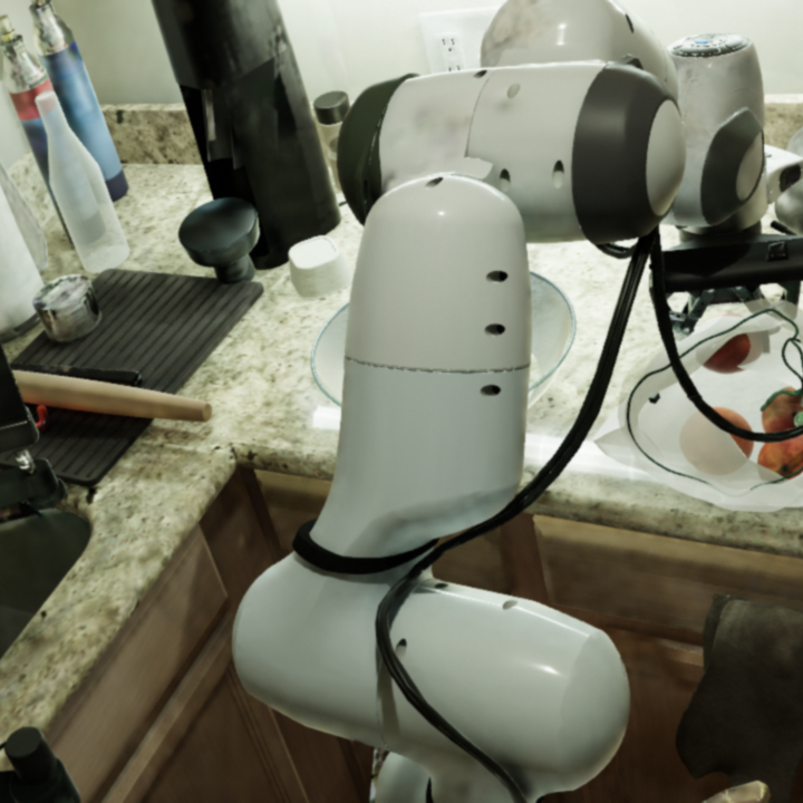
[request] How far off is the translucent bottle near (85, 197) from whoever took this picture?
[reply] 1.93 m
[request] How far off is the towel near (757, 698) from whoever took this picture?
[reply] 1.34 m
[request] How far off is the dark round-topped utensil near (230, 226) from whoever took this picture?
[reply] 1.79 m
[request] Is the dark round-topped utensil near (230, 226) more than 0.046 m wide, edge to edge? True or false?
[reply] True
